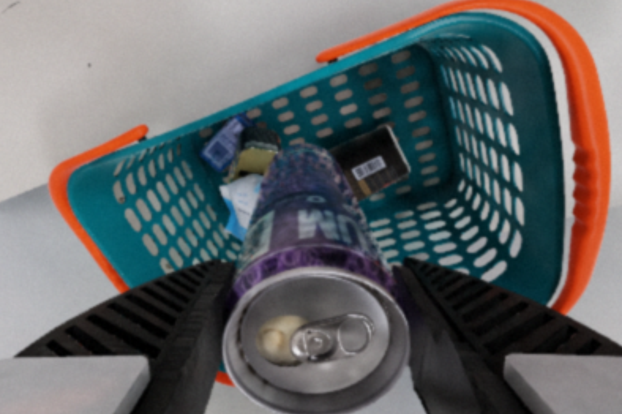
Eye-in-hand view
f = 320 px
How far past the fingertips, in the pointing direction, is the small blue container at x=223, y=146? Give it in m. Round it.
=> 0.30 metres forward.
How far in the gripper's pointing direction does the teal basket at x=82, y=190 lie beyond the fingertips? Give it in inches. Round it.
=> 6 inches ahead.
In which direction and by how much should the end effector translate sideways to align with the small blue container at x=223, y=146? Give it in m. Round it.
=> 0.10 metres left, more or less.
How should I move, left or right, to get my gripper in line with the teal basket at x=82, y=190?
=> Left, I think.
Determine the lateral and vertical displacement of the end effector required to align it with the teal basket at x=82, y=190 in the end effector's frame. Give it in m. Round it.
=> Go 0.18 metres left and 0.01 metres up.
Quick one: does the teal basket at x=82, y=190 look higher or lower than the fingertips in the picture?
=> The teal basket at x=82, y=190 is higher in the picture.
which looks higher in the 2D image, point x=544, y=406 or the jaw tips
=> The jaw tips are higher in the 2D image.
